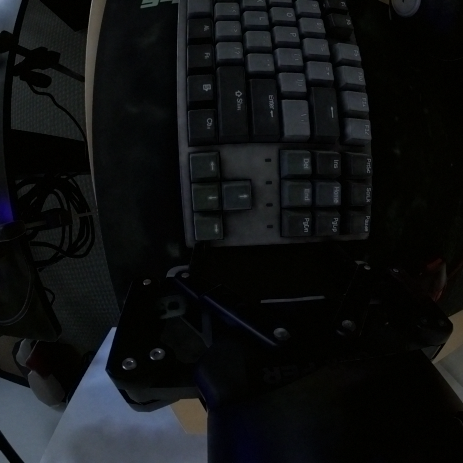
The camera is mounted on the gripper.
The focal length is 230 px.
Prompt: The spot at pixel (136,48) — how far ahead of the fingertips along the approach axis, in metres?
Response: Around 0.03 metres forward.

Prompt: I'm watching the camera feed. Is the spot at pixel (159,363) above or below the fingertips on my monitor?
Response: In the photo, the spot at pixel (159,363) is below the fingertips.

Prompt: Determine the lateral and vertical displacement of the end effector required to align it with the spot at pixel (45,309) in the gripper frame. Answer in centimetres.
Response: The sideways and vertical offset from the gripper's axis to the spot at pixel (45,309) is 27 centimetres to the left and 10 centimetres down.

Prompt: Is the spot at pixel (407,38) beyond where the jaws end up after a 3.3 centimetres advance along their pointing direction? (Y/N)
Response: N

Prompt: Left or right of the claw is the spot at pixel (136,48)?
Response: Easy: left.

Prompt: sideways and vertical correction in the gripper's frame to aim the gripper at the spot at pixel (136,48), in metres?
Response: Move the gripper 0.10 metres to the left and 0.16 metres up.

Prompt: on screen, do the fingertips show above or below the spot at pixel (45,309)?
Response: In the picture, the fingertips are above the spot at pixel (45,309).

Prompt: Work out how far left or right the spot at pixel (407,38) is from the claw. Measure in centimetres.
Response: Close to 14 centimetres to the right.

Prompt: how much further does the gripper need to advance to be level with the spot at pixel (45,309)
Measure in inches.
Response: 1 inch more.

